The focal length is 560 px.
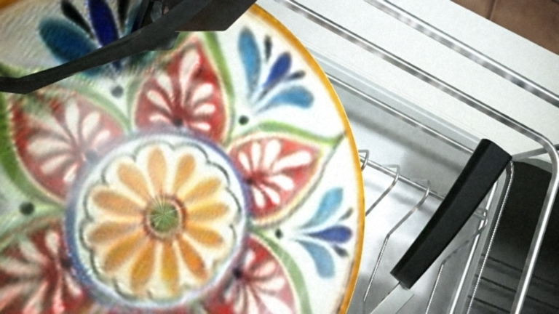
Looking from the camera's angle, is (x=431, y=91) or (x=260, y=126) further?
(x=431, y=91)

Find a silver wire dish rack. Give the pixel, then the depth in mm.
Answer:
[482,106], 361 mm

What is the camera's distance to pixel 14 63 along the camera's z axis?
257 mm

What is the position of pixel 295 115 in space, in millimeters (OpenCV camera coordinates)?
(10, -25, 341)

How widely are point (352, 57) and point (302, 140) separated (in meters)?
0.13

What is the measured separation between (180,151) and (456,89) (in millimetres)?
180

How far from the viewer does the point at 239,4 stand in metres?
0.22

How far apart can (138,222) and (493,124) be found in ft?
1.02

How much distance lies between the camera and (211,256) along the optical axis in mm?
315

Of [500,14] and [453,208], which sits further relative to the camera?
[500,14]

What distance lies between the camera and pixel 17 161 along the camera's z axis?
263 millimetres

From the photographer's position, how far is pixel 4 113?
0.843 feet

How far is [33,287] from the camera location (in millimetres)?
264

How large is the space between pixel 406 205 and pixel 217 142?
0.593 feet

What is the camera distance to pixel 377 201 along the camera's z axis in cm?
37.6

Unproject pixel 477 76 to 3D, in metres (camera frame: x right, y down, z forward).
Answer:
(0.166, -0.068, 0.468)

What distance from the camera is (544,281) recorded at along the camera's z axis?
27.05 inches

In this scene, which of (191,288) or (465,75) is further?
(465,75)
